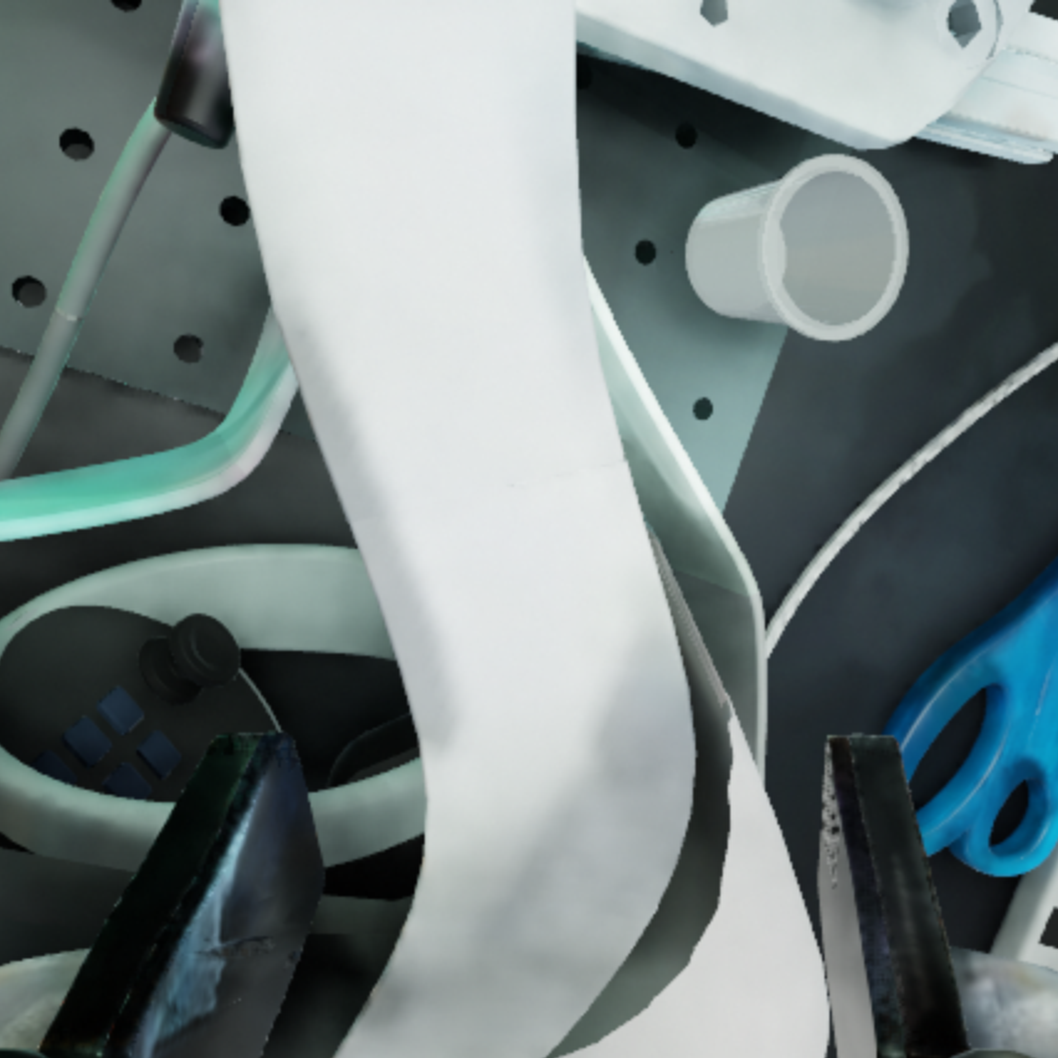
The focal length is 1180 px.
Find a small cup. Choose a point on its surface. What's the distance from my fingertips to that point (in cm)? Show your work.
Where the fingertips would meet: pixel (570, 784), depth: about 12.5 cm
Small cup: pixel (850, 239), depth: about 24.4 cm
Forward = object depth - fingertip depth = 24.4 - 12.5 = 11.9 cm
Right of the fingertips: about 4.4 cm
Down from the fingertips: about -9.3 cm
Distance = sqrt(forward^2 + right^2 + down^2) = sqrt(11.9^2 + 4.4^2 + (-9.3)^2) = 15.7 cm
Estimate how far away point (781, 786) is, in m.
0.317
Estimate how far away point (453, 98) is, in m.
0.105
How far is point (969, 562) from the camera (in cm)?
33.3
